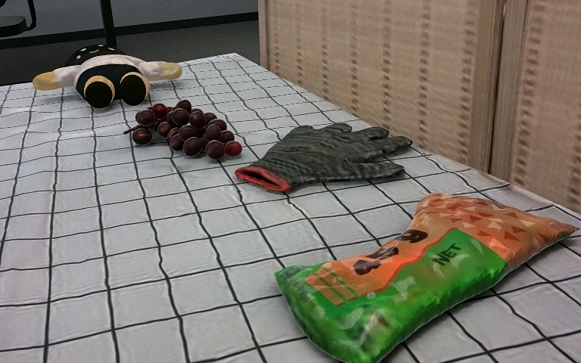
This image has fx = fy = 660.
Query: whats closer to the camera the grey knitted glove @ [324, 159] or point [143, 338]
Result: point [143, 338]
Query: distance camera point [58, 165]
Say it as you would aloud.
Result: sixty-four centimetres
Query: Which has the larger distance to the camera, point [566, 201] or point [513, 352]?
Result: point [566, 201]
Query: How far from the camera would you say point [315, 308] is? Say it as you would aloud.
Result: thirty-six centimetres
